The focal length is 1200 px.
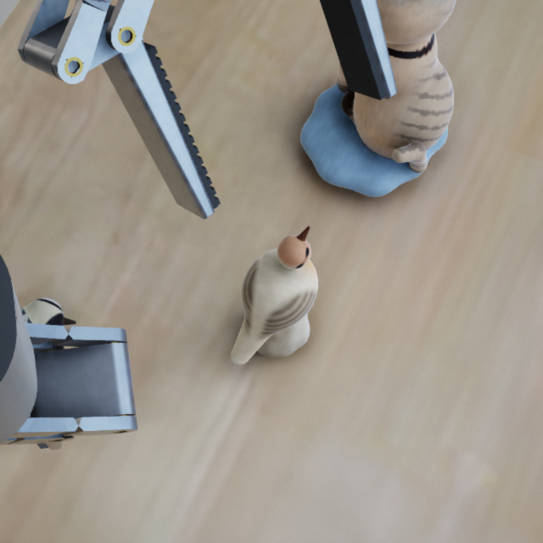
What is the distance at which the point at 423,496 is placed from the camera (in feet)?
1.602

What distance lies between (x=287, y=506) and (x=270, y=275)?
0.311ft

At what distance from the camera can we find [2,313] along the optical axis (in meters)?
0.248

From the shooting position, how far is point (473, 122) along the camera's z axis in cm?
57.8

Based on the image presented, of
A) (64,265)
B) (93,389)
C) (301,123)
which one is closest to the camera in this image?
(93,389)

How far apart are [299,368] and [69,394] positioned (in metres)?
0.169

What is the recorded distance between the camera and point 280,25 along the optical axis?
60.1cm

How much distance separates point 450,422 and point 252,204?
134 mm

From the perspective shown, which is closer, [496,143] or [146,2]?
[146,2]

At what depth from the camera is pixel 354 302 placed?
20.82 inches

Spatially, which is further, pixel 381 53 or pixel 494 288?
pixel 494 288

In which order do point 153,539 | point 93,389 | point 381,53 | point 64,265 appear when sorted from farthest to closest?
1. point 64,265
2. point 153,539
3. point 381,53
4. point 93,389

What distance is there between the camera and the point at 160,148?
1.307 feet

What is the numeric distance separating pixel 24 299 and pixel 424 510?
19.3 centimetres

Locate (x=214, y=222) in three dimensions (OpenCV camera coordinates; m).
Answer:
(-0.026, -0.022, 0.545)

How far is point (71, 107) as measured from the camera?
0.571 m

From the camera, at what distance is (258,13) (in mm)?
603

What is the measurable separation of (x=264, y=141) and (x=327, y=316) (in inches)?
3.76

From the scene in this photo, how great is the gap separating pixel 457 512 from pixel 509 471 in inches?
1.14

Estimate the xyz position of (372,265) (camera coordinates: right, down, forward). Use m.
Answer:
(0.045, -0.003, 0.538)

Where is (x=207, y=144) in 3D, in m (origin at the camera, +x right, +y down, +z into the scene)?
(-0.030, -0.060, 0.565)

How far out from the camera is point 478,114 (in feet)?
1.905

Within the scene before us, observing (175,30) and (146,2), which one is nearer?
(146,2)
